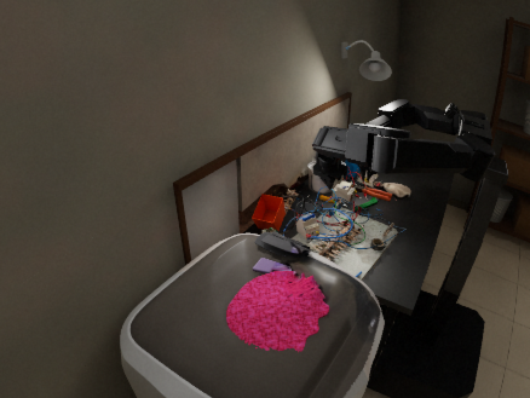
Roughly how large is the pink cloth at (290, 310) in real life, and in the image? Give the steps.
Physical size ≈ 23.7 cm
Opposite edges: (227, 308), (327, 312)
Size in pixels = sqrt((327 - 227)^2 + (312 - 308)^2) = 100 px
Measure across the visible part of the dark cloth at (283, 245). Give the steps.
Physical size ≈ 15.9 cm
Opposite edges: (259, 235), (307, 256)
Size in pixels = sqrt((307 - 259)^2 + (256 - 235)^2) = 52 px
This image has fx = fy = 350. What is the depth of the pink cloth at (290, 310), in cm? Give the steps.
Distance from the camera = focal length * physical size / size in pixels = 350 * 23.7 / 100 = 83.0 cm
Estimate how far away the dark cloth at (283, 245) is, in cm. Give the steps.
Distance from the camera = focal length * physical size / size in pixels = 350 * 15.9 / 52 = 107.0 cm
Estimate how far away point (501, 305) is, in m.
1.910
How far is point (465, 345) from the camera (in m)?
1.439
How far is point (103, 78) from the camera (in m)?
0.667
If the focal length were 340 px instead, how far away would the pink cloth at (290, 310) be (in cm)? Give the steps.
Distance from the camera = focal length * physical size / size in pixels = 340 * 23.7 / 100 = 80.6 cm
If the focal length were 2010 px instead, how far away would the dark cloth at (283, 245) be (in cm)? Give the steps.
Distance from the camera = focal length * physical size / size in pixels = 2010 * 15.9 / 52 = 614.6 cm
